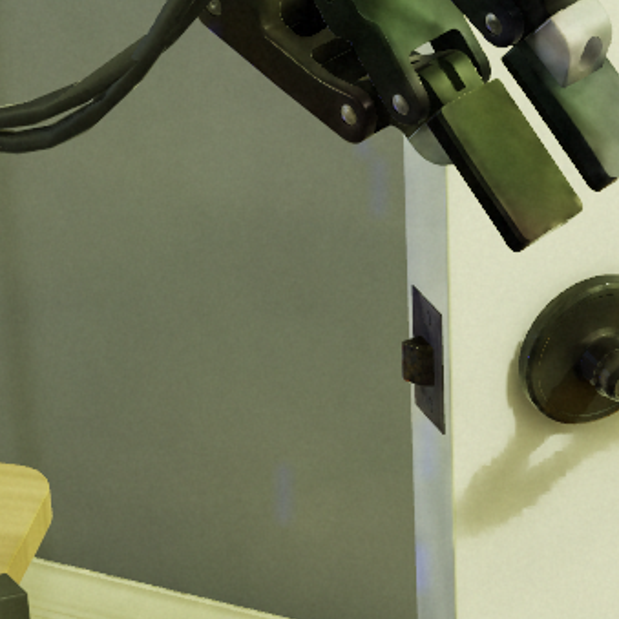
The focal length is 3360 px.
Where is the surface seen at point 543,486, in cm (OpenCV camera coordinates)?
(9.4, 7.2, 136.2)

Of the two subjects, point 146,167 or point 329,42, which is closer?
point 329,42

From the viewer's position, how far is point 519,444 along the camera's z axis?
1344 millimetres

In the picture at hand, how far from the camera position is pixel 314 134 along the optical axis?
2195 millimetres

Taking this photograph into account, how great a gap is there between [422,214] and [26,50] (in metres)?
1.003

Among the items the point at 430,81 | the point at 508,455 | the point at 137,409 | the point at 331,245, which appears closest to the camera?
the point at 430,81

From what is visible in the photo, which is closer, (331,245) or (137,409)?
(331,245)

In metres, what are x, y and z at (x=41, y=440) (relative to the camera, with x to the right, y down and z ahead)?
(-0.194, 0.095, 2.441)

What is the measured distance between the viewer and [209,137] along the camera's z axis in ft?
7.323

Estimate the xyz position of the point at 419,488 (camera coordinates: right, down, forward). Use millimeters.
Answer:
(45, 73, 1373)

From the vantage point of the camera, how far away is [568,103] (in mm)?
760

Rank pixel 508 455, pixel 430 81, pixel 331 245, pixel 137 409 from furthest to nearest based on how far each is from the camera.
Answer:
pixel 137 409 → pixel 331 245 → pixel 508 455 → pixel 430 81

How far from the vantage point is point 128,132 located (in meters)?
2.257

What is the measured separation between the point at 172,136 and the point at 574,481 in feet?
3.009

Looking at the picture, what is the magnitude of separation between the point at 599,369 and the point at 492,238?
2.83 inches

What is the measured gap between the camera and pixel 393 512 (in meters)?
2.340

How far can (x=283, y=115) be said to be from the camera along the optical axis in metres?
2.198

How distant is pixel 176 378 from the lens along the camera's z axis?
2356 mm

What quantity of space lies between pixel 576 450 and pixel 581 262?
0.090 metres

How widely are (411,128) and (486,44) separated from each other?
44.1cm

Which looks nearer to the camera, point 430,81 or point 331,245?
point 430,81

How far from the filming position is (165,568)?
8.065 ft

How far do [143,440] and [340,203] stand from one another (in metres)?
0.282
